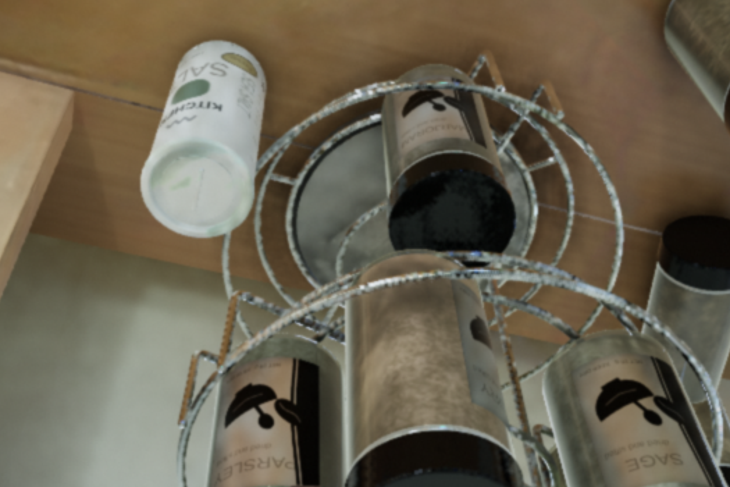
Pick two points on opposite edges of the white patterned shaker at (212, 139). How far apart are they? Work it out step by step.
Real size ≈ 3.8 cm
Opposite edges: (157, 133), (258, 144)
Size in the image = √((258 - 157)² + (144 - 133)²) = 102 px
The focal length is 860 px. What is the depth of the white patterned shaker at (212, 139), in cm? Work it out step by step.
Depth = focal length × real size / size in the image = 860 × 3.8 / 102 = 32.0 cm
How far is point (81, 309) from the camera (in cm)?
45.2
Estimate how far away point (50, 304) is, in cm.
44.9
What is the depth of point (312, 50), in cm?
36.8
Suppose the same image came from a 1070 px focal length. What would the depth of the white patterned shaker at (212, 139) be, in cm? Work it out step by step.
Depth = focal length × real size / size in the image = 1070 × 3.8 / 102 = 39.9 cm
